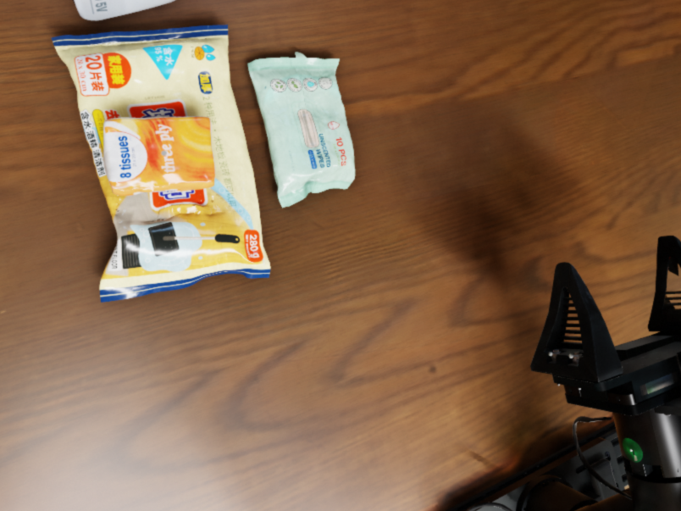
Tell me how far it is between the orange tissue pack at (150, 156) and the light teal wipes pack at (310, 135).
144 mm.
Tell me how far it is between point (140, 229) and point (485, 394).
367 mm.
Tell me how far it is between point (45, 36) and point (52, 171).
108 mm.
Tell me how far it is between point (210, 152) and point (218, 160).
39 mm.
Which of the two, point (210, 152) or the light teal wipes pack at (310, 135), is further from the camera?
The light teal wipes pack at (310, 135).
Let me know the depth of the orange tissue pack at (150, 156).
412 mm.
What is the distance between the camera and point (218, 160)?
465 mm.
